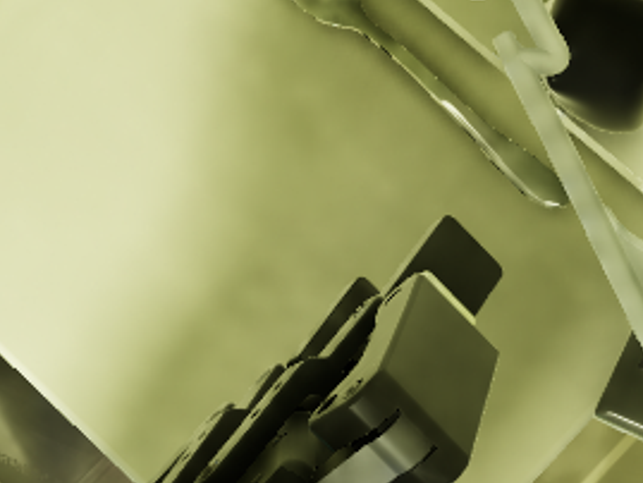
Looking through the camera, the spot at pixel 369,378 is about 346 mm away.
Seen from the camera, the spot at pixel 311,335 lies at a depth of 451 mm.
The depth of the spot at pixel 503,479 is 675 mm.
